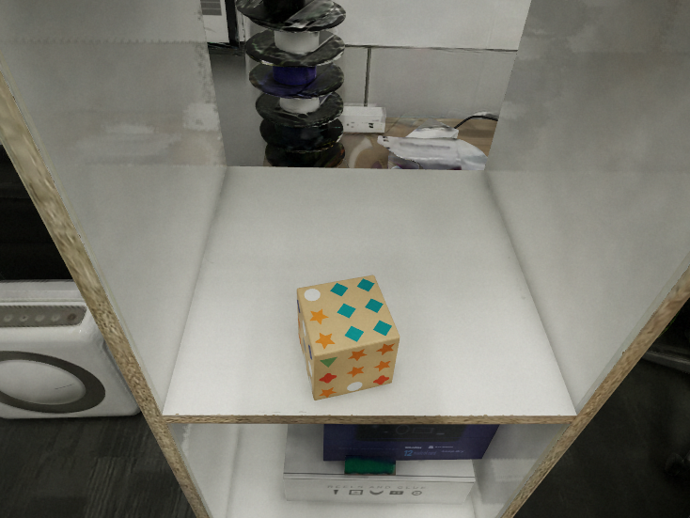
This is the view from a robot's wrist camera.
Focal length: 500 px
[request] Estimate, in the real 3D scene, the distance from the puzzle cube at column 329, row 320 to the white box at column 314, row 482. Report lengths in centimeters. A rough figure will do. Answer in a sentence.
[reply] The 3D distance between the puzzle cube at column 329, row 320 and the white box at column 314, row 482 comes to 30 centimeters.
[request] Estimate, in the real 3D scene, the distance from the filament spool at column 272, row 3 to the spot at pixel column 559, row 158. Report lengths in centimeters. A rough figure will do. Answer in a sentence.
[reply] The 3D distance between the filament spool at column 272, row 3 and the spot at pixel column 559, row 158 comes to 80 centimeters.
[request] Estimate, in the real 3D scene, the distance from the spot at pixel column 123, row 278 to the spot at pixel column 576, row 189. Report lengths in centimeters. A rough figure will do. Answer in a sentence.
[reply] The 3D distance between the spot at pixel column 123, row 278 and the spot at pixel column 576, row 189 comes to 30 centimeters.
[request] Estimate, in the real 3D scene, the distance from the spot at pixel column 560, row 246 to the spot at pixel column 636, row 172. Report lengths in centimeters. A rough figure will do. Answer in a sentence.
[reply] The 3D distance between the spot at pixel column 560, row 246 and the spot at pixel column 636, row 172 comes to 10 centimeters.
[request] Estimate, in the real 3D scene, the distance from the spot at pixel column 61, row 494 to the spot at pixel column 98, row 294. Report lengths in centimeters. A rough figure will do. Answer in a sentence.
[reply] The 3D distance between the spot at pixel column 61, row 494 and the spot at pixel column 98, row 294 comes to 139 centimeters.
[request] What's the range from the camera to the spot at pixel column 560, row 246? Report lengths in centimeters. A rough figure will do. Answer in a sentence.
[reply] The spot at pixel column 560, row 246 appears at a camera distance of 37 centimeters.
